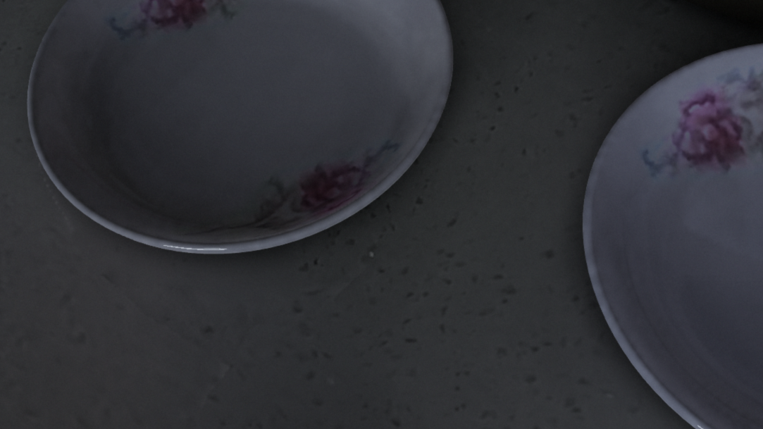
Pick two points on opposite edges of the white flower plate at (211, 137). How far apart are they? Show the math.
Physical span ≈ 15.0 cm
Edge pixels: (27, 93), (448, 93)
Span in the image = 448 - 27 = 421 px
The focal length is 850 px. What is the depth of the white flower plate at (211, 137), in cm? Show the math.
Distance from the camera = focal length · physical span / span in the image = 850 · 15.0 / 421 = 30.3 cm
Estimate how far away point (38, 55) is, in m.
0.312
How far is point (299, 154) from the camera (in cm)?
30.7
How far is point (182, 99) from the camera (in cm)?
32.4
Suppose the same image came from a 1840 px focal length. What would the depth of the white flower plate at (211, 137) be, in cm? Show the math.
Distance from the camera = focal length · physical span / span in the image = 1840 · 15.0 / 421 = 65.6 cm
